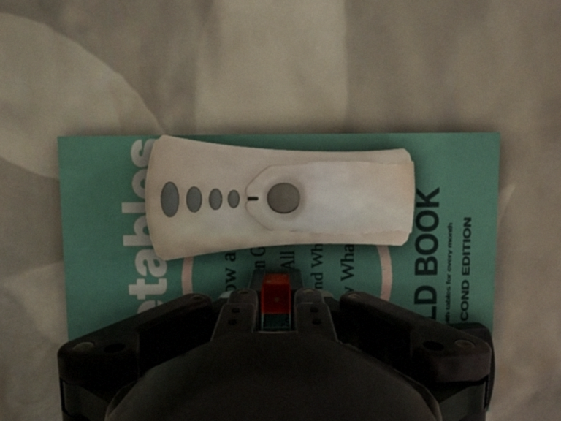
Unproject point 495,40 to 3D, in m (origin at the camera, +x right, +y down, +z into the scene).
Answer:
(0.125, -0.098, 0.213)

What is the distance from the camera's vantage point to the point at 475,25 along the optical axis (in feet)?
0.69

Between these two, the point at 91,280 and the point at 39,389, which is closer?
the point at 91,280

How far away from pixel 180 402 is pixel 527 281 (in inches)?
9.78

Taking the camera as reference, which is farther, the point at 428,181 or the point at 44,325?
the point at 44,325

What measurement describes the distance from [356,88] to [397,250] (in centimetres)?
9.6

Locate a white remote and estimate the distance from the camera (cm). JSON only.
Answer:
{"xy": [294, 206], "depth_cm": 16.7}

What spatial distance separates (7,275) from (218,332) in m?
0.19

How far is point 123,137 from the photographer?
0.646ft

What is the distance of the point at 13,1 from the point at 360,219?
0.23 meters

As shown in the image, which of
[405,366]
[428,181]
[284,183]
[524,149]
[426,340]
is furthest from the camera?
[524,149]

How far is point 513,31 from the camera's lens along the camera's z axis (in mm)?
214

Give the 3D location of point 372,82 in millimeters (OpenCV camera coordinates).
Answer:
(55, -75, 217)

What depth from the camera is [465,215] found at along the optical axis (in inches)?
7.97

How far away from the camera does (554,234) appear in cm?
23.0

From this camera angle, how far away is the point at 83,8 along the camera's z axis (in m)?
0.21

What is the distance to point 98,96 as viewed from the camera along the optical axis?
220mm

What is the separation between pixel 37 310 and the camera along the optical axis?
0.23 metres
